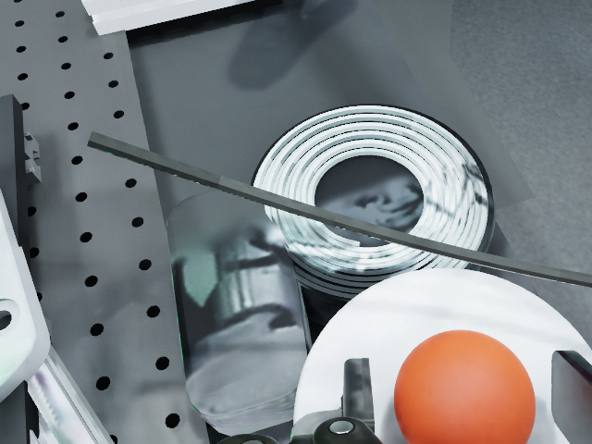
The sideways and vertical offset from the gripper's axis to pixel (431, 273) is 0.2 centimetres to the left and 2.3 centimetres up.
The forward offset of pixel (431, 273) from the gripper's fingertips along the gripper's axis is 4.0 centimetres.
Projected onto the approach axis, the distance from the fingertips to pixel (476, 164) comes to 11.3 centimetres.
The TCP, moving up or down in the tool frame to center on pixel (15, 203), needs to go 4.3 centimetres up.
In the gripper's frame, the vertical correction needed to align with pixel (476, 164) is 5.9 centimetres up.
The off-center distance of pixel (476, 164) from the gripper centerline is 3.0 centimetres to the right.
